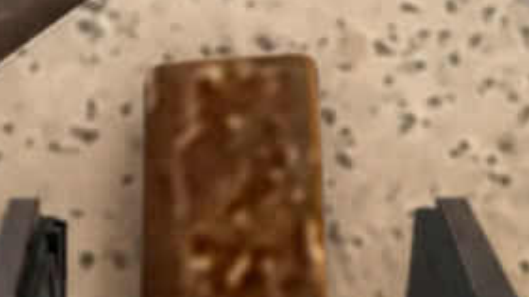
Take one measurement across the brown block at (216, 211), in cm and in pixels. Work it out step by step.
Actual span ≈ 3.0 cm
Edge pixels: (139, 211), (324, 211)
Span in the image = 324 - 139 = 185 px
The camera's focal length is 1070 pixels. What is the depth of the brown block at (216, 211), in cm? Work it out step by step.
Distance = focal length · actual span / span in the image = 1070 · 3.0 / 185 = 17.4 cm
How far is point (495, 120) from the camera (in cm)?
20.2
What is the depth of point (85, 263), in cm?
19.2
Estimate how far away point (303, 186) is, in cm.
16.8
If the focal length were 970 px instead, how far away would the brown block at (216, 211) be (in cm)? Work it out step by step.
Distance = focal length · actual span / span in the image = 970 · 3.0 / 185 = 15.7 cm
